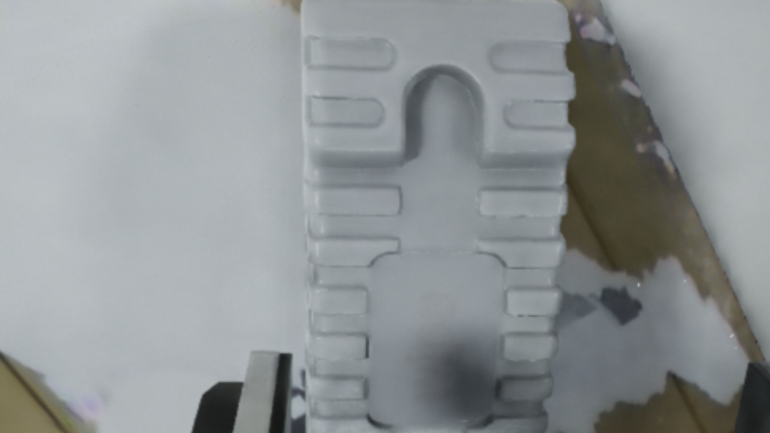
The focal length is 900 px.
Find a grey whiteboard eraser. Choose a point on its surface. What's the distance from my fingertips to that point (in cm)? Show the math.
Where the fingertips would meet: pixel (505, 378), depth ≈ 17.2 cm
Grey whiteboard eraser: pixel (474, 163), depth ≈ 18.9 cm
Forward = object depth - fingertip depth = 18.9 - 17.2 = 1.7 cm
Right of the fingertips ≈ -0.4 cm
Down from the fingertips ≈ -4.4 cm
Total distance = √(forward² + right² + down²) = √(1.7² + (-0.4)² + (-4.4)²) = 4.7 cm
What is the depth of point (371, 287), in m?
0.192
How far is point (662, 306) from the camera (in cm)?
25.5
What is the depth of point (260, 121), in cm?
22.9
